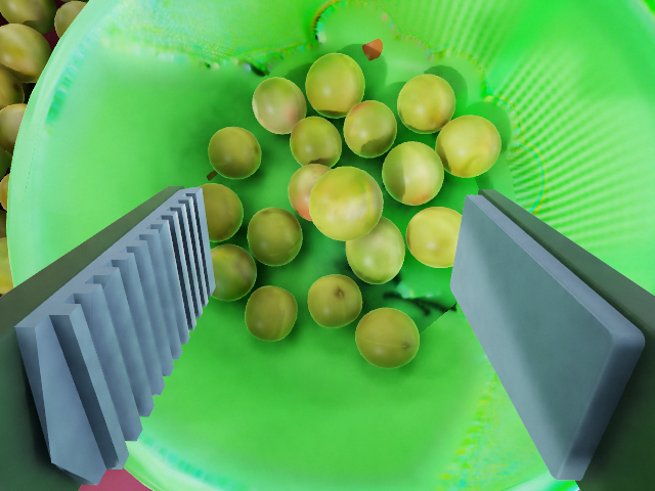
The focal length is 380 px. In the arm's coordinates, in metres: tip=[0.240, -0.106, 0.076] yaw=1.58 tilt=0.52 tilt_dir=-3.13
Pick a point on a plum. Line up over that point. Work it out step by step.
Plum: at (397, 336)
Going straight down, the gripper lands at: (328, 263)
Offset right in the image: about 0.034 m
Offset up in the image: about -0.036 m
Image right, in the arm's axes = (cos(yaw), sin(yaw)) = (cos(1.58), sin(1.58)) = (-0.009, 1.000)
Image up, in the arm's axes = (-sin(yaw), cos(yaw)) = (-1.000, -0.009)
Move = offset right * image right + offset up * image up = 0.034 * (-0.009, 1.000) + (-0.036) * (-1.000, -0.009) = (0.036, 0.034) m
New position = tip + move = (0.240, -0.106) + (0.036, 0.034) = (0.276, -0.072) m
Distance to move = sqrt(0.036^2 + 0.034^2) = 0.050 m
Lined up already (within 0.02 m)? 0.050 >= 0.02, so no
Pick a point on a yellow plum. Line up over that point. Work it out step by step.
Yellow plum: at (460, 145)
Going straight down, the gripper lands at: (328, 263)
Offset right in the image: about 0.070 m
Offset up in the image: about 0.063 m
Image right, in the arm's axes = (cos(yaw), sin(yaw)) = (cos(1.58), sin(1.58)) = (-0.009, 1.000)
Image up, in the arm's axes = (-sin(yaw), cos(yaw)) = (-1.000, -0.009)
Move = offset right * image right + offset up * image up = 0.070 * (-0.009, 1.000) + 0.063 * (-1.000, -0.009) = (-0.064, 0.069) m
New position = tip + move = (0.240, -0.106) + (-0.064, 0.069) = (0.176, -0.037) m
Distance to move = sqrt((-0.064)^2 + 0.069^2) = 0.094 m
Lined up already (within 0.02 m)? 0.094 >= 0.02, so no
